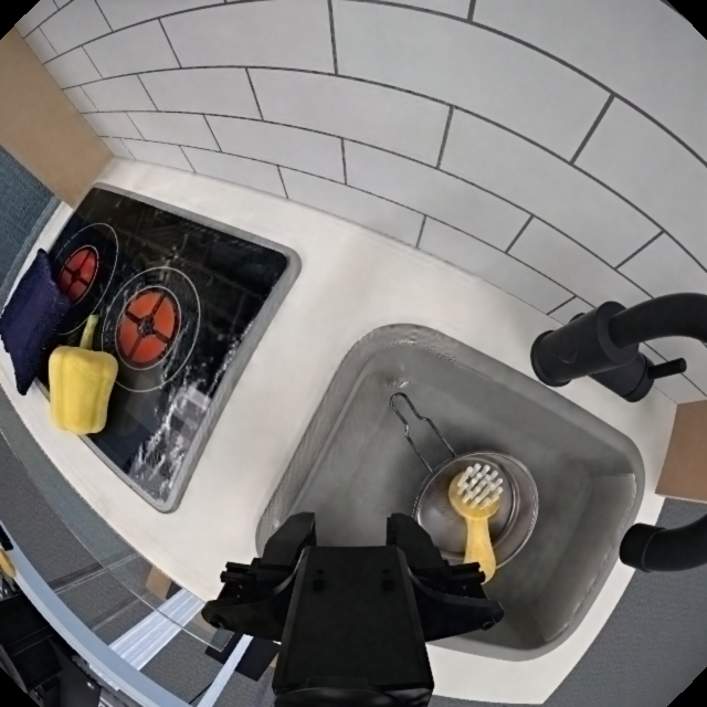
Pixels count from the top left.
Question: the 3d offset from hand to the yellow bell pepper in hand frame
Answer: Left 168 mm, up 71 mm, forward 6 mm

Question: the 3d offset from hand to the purple cloth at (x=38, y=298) in hand frame
Answer: Left 278 mm, up 131 mm, forward 53 mm

Question: the 3d offset from hand to the spot at (x=170, y=417) in hand frame
Answer: Left 114 mm, up 43 mm, forward 40 mm

Question: the 3d offset from hand to the spot at (x=483, y=538) in hand frame
Answer: Right 95 mm, down 51 mm, forward 51 mm

Question: the 3d offset from hand to the spot at (x=42, y=234) in hand frame
Answer: Left 352 mm, up 215 mm, forward 100 mm

Question: Can you confirm the yellow brush lies to the right of the end effector? Yes or no?
Answer: Yes

Question: how far is the yellow brush in front of gripper along the direction its pointing
Answer: 55 mm

